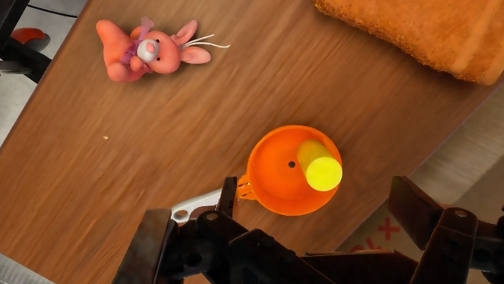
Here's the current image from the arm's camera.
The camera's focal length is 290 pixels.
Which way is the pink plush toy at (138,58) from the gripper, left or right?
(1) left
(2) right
(1)
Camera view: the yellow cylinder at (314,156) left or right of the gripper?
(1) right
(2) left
(1)
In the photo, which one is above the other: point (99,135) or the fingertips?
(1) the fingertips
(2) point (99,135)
(2)
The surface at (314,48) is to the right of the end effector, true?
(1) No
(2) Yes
(2)
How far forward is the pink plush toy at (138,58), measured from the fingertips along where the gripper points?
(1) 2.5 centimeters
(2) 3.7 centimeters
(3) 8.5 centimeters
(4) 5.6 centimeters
(3)
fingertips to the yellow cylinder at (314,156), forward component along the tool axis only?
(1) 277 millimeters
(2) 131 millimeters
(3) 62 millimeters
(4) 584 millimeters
(3)
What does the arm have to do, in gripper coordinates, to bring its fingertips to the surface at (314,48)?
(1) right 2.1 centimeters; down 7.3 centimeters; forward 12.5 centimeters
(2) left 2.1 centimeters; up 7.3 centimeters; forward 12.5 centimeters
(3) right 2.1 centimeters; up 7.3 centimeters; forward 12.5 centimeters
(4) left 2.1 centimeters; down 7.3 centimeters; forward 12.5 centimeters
(3)
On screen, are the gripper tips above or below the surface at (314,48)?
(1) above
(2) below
(2)
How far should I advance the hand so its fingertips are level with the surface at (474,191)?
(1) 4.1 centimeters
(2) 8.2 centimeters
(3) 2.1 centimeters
(2)
